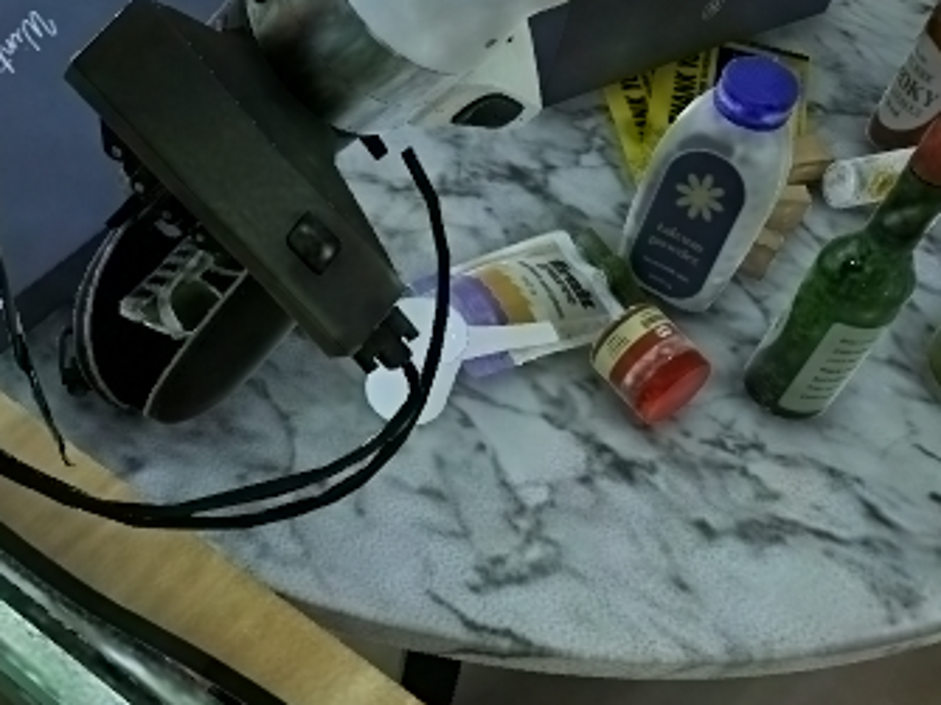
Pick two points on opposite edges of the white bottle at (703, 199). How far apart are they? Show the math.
Physical size ~ 6.7 cm
Endpoints: (646, 170), (760, 228)
Size in pixels = sqrt((760 - 646)**2 + (228 - 170)**2) = 128 px
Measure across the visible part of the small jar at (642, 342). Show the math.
Physical size ~ 4.3 cm
Endpoints: (605, 379), (668, 319)
Size in pixels = sqrt((668 - 605)**2 + (379 - 319)**2) = 87 px
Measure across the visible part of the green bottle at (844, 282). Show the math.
Physical size ~ 4.8 cm
Endpoints: (814, 259), (894, 319)
Size in pixels = sqrt((894 - 814)**2 + (319 - 259)**2) = 100 px
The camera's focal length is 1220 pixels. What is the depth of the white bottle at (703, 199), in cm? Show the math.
Depth = focal length * physical size / size in pixels = 1220 * 6.7 / 128 = 63.9 cm
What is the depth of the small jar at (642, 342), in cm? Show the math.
Depth = focal length * physical size / size in pixels = 1220 * 4.3 / 87 = 60.3 cm
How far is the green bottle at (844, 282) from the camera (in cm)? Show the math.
Depth = focal length * physical size / size in pixels = 1220 * 4.8 / 100 = 58.6 cm
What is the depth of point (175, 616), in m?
0.50
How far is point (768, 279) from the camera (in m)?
0.73
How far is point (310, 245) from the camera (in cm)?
43.9
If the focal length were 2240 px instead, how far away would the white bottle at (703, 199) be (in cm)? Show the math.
Depth = focal length * physical size / size in pixels = 2240 * 6.7 / 128 = 117.2 cm
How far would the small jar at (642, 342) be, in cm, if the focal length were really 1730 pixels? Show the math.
Depth = focal length * physical size / size in pixels = 1730 * 4.3 / 87 = 85.5 cm
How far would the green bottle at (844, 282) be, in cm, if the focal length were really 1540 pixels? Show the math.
Depth = focal length * physical size / size in pixels = 1540 * 4.8 / 100 = 73.9 cm
